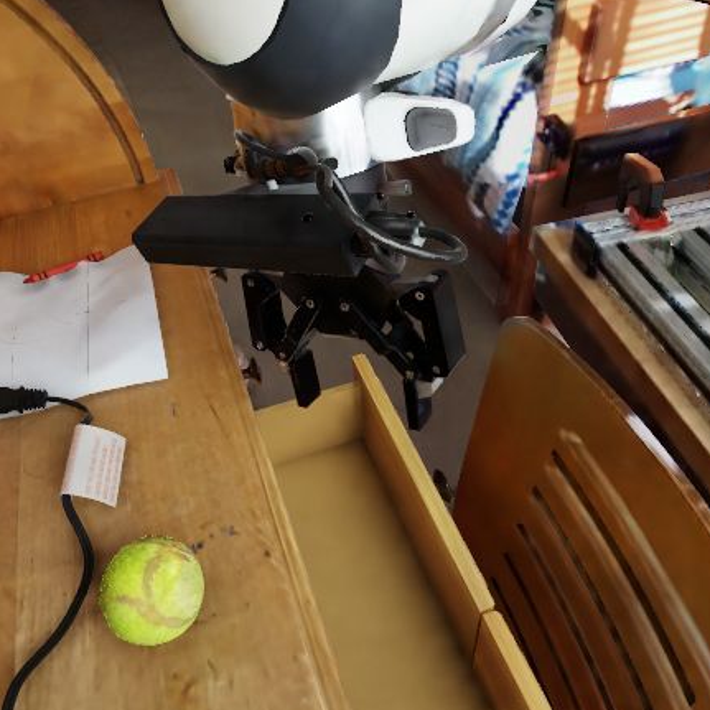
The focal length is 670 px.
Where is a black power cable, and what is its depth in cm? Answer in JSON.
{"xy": [94, 476], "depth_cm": 49.3}
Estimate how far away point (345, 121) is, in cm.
34.3
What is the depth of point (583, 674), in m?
0.500
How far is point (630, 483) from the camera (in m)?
0.454
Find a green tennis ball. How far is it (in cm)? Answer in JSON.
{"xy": [137, 579], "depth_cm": 39.0}
